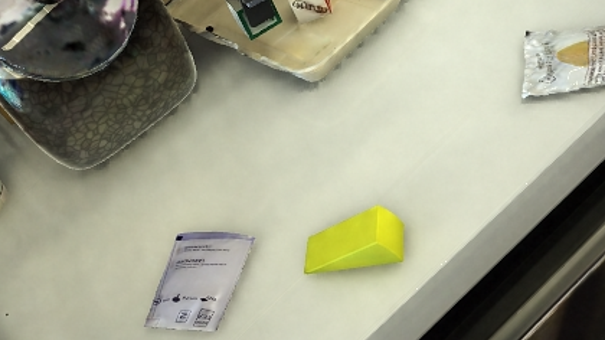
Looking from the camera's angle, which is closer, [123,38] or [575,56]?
[575,56]

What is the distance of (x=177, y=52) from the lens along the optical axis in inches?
24.55

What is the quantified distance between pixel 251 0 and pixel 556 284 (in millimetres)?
279

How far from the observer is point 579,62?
1.691 ft

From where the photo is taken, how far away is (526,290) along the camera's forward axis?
49.9 centimetres

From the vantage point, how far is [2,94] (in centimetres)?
57.0

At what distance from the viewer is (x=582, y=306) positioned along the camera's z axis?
501 mm

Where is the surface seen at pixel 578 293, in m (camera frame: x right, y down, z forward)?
(0.173, 0.077, 0.489)

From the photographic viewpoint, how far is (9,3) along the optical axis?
21.26 inches

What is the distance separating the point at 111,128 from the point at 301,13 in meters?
0.20

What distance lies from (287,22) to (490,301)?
12.71 inches

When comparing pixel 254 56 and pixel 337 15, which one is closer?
pixel 254 56

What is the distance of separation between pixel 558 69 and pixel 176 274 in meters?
0.30

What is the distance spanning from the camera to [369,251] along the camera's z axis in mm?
469

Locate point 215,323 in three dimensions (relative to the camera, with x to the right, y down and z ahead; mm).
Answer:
(-57, 100, 492)

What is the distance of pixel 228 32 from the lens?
28.38 inches

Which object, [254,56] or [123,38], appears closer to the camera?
[123,38]
